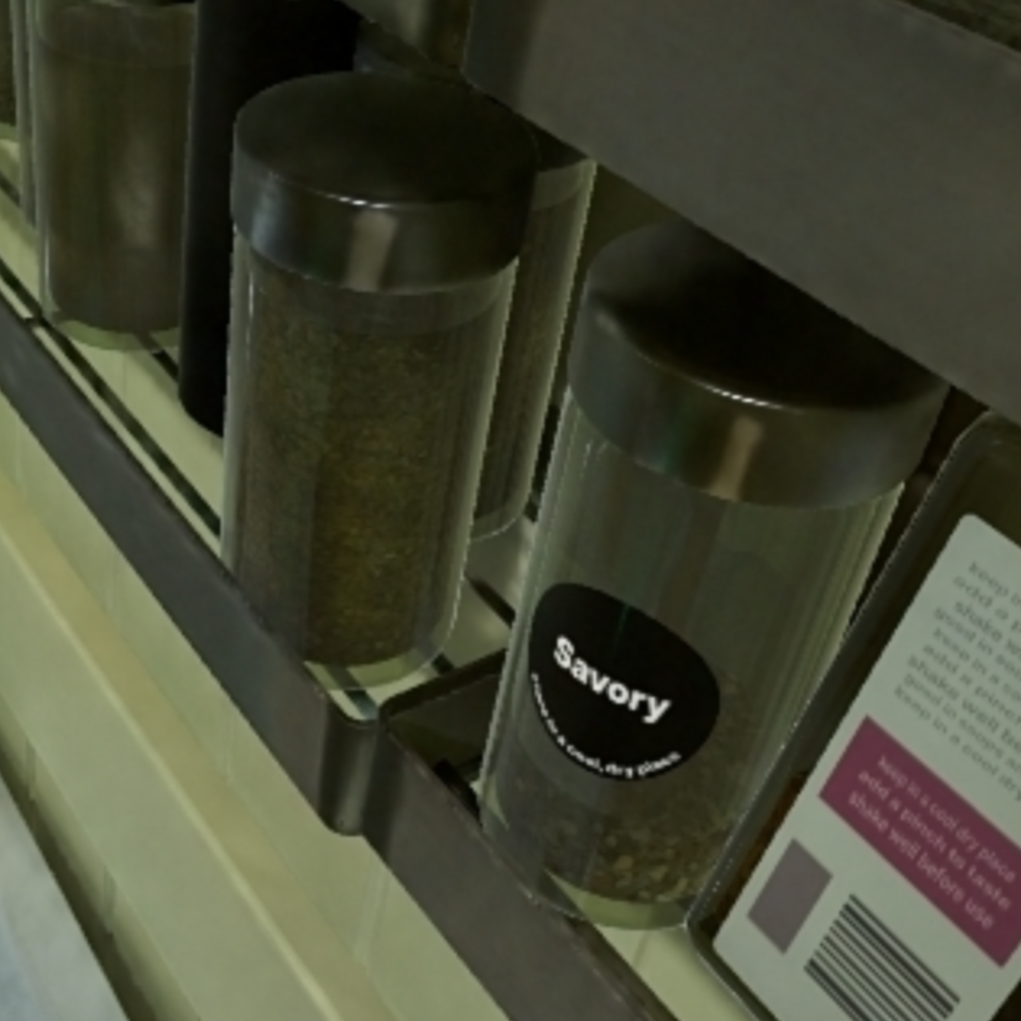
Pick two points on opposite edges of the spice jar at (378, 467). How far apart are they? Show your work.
Physical span ~ 4.1 cm
Endpoints: (223, 450), (478, 479)
Span in the image = sqrt((478 - 223)**2 + (479 - 450)**2) = 257 px
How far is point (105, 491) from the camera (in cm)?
28.1
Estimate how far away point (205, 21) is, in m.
0.257
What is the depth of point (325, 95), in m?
0.217
